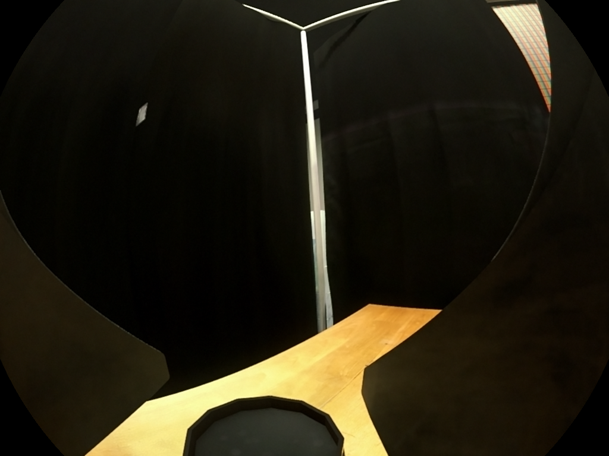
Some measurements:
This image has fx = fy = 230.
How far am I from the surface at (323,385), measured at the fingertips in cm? approx. 26.6 cm
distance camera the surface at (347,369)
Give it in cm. approx. 30.6 cm
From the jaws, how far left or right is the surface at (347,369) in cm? 8.4 cm to the right
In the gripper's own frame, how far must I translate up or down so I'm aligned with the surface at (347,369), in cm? 15.9 cm down
